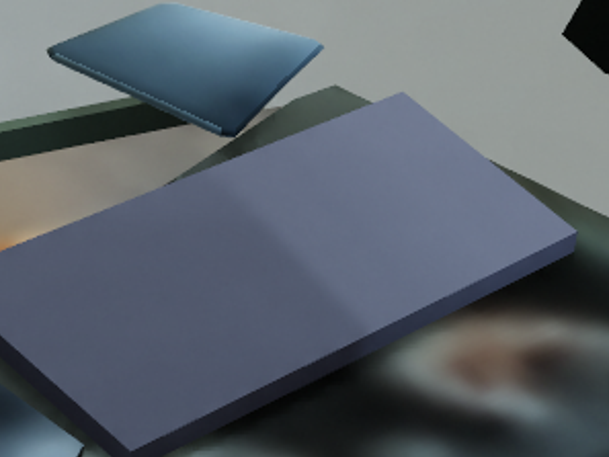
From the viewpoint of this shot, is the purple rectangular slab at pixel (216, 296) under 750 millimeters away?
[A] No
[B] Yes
A
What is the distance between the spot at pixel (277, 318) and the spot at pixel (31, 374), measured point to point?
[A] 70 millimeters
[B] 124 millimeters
A
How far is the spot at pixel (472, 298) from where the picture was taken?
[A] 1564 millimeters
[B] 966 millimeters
B
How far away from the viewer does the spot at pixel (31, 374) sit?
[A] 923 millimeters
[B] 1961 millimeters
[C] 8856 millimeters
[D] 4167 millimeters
A
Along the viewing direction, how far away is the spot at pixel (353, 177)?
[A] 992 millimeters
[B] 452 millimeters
A
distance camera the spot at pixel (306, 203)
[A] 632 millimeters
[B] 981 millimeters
B
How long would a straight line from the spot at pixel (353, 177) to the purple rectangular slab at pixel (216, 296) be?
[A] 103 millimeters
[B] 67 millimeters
B
